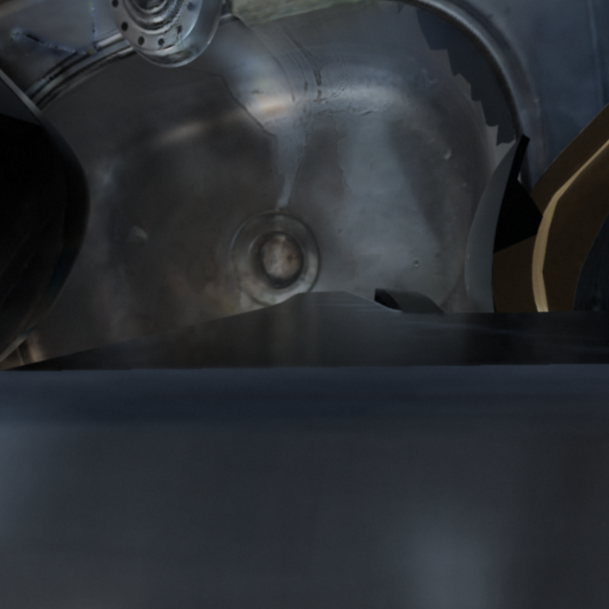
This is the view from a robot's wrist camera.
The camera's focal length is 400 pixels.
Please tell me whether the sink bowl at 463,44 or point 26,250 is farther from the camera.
Point 26,250 is farther.
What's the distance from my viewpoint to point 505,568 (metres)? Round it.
That's 0.02 metres.
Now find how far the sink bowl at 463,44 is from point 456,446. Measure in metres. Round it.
That's roughly 0.30 metres.
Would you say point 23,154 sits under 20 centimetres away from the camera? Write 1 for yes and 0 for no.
0
